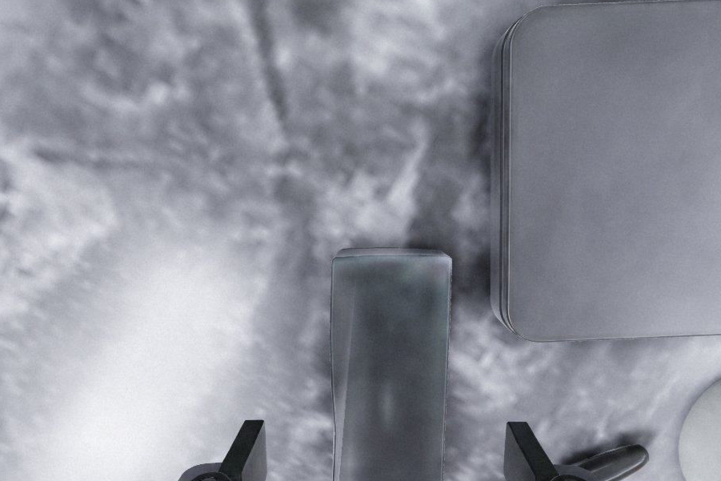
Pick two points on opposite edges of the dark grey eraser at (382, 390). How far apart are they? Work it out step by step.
True size ≈ 4.8 cm
Edge pixels: (331, 389), (447, 392)
Size in the image = √((447 - 331)² + (392 - 389)²) = 116 px
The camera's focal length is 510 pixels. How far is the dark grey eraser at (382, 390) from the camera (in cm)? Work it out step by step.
Depth = focal length · true size / size in the image = 510 · 4.8 / 116 = 21.1 cm
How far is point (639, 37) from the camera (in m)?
0.18
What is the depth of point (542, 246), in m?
0.20
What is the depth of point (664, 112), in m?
0.19
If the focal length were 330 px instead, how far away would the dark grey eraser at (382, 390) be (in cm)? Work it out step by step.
Depth = focal length · true size / size in the image = 330 · 4.8 / 116 = 13.7 cm
